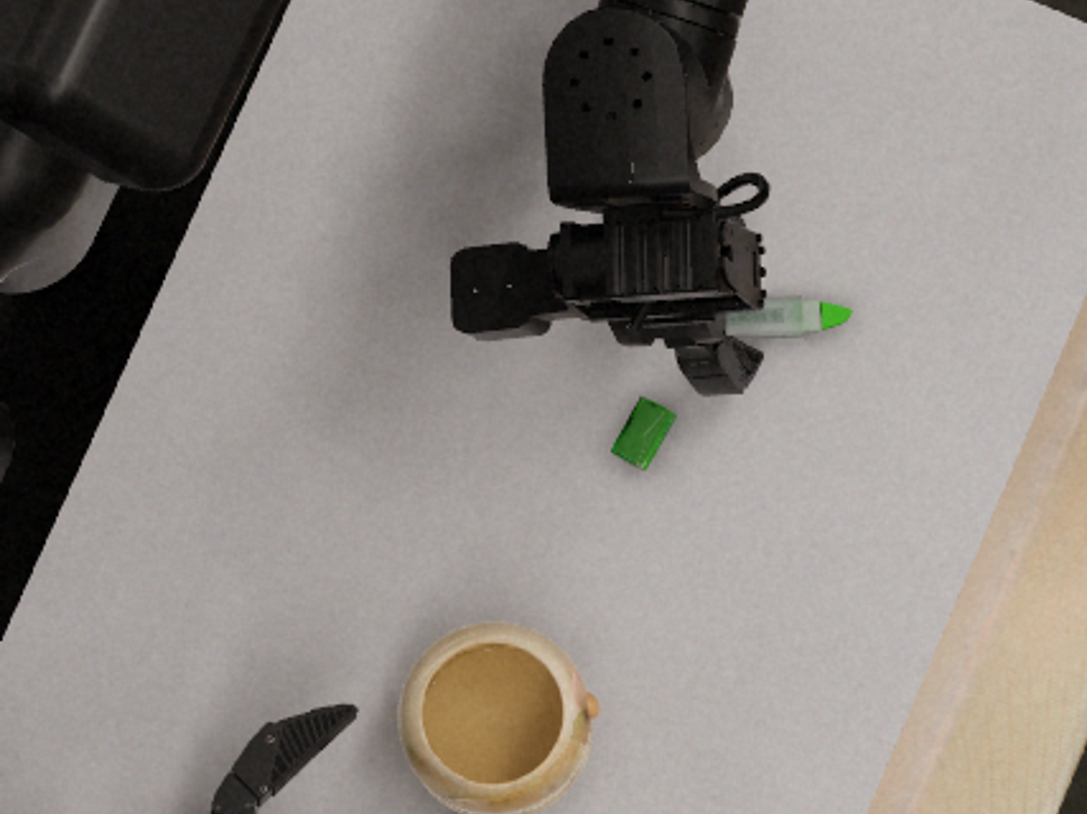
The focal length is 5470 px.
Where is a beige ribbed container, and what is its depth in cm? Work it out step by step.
Pixel: (525, 738)
Edges: (425, 650), (567, 792)
Span in pixels = √((567 − 425)² + (792 − 650)²) = 201 px
Real span ≈ 11.6 cm
Distance = focal length × real span / span in pixels = 5470 × 11.6 / 201 = 315.7 cm
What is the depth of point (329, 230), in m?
3.18
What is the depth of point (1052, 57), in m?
3.21
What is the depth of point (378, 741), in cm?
313.2
